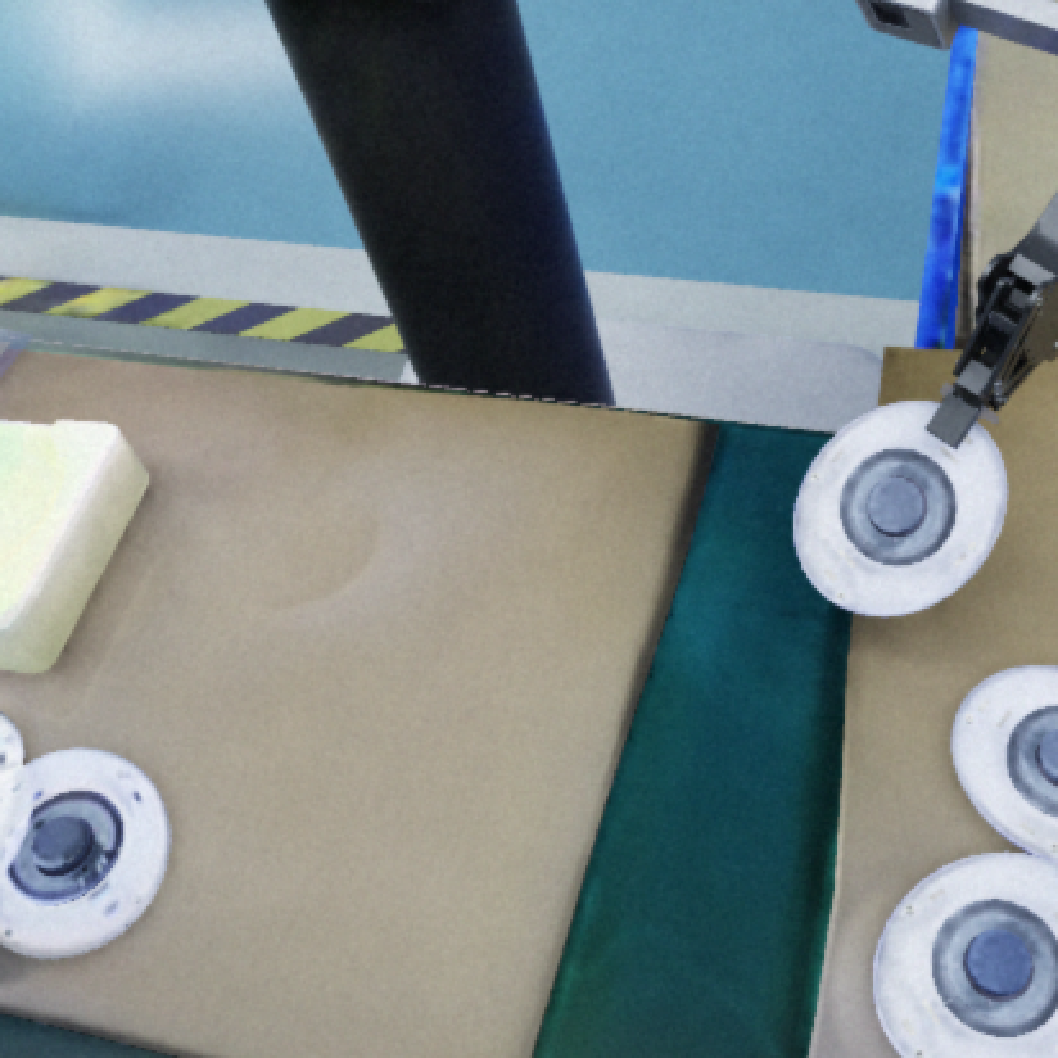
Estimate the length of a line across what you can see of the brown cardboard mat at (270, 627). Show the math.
True size ≈ 33.5 cm
Endpoints: (168, 1055), (328, 385)
Apparent size = √((328 - 168)² + (1055 - 385)²) = 689 px
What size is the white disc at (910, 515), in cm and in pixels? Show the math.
True size ≈ 8.5 cm
Endpoints: (811, 465), (988, 554)
Apparent size = √((988 - 811)² + (554 - 465)²) = 198 px
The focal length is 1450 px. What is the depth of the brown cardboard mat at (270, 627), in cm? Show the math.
Depth = focal length × true size / apparent size = 1450 × 33.5 / 689 = 70.5 cm
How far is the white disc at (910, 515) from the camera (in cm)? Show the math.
Depth = focal length × true size / apparent size = 1450 × 8.5 / 198 = 62.2 cm
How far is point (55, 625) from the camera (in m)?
0.69
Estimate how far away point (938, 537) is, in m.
0.61
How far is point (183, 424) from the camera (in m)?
0.79
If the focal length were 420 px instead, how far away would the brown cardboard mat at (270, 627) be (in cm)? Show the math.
Depth = focal length × true size / apparent size = 420 × 33.5 / 689 = 20.4 cm
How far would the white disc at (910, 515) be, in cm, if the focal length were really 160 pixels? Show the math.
Depth = focal length × true size / apparent size = 160 × 8.5 / 198 = 6.9 cm
